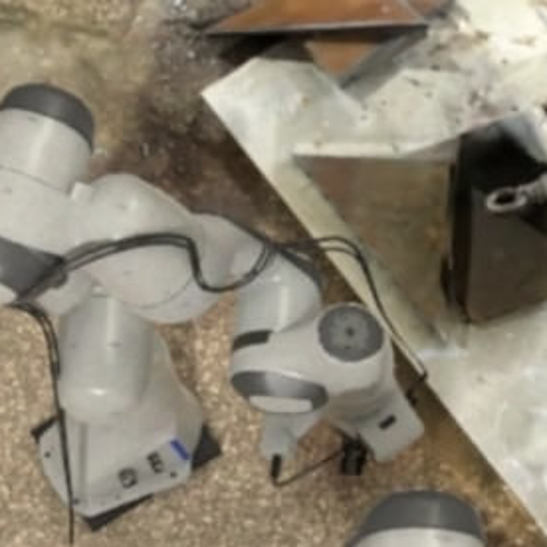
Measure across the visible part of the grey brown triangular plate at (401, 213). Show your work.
Actual size ≈ 14.6 cm
Edges: (368, 251), (449, 184)
Size in pixels = sqrt((449 - 368)^2 + (251 - 184)^2) = 105 px
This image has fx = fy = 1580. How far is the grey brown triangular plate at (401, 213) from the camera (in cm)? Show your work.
Distance = focal length * actual size / size in pixels = 1580 * 14.6 / 105 = 219.7 cm
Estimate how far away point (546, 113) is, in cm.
206.5
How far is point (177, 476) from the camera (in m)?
2.076
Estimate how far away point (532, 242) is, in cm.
207.4
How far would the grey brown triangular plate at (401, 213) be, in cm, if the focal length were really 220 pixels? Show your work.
Distance = focal length * actual size / size in pixels = 220 * 14.6 / 105 = 30.6 cm
